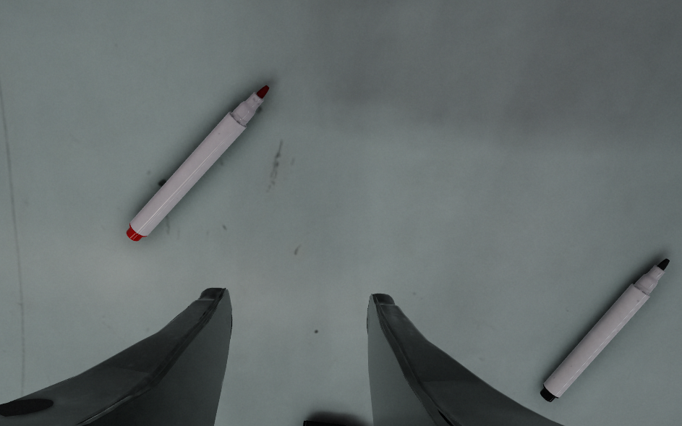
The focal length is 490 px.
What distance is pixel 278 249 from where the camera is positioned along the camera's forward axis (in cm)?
22.2

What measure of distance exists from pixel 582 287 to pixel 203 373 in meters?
0.190

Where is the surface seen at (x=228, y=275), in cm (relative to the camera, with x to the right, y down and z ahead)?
(-5.2, 2.9, 22.5)

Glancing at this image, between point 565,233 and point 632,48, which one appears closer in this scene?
point 632,48

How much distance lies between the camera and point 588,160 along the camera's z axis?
0.696 ft

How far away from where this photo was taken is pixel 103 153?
20.4 cm

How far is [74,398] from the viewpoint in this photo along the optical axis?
70 millimetres

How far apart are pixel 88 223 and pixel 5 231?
0.123ft

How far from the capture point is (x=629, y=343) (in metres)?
0.245

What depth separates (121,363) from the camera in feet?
0.283

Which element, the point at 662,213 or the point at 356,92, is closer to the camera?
the point at 356,92

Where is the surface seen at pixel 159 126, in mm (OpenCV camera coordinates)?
(-76, -36, 201)

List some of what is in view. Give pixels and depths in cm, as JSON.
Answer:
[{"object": "white pen", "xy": [610, 327], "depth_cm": 23.1}]

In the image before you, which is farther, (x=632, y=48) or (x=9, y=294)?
(x=9, y=294)

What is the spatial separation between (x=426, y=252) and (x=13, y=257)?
18.8 centimetres

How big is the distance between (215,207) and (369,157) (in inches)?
2.80

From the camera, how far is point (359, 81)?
0.198 meters

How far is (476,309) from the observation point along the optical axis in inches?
9.27
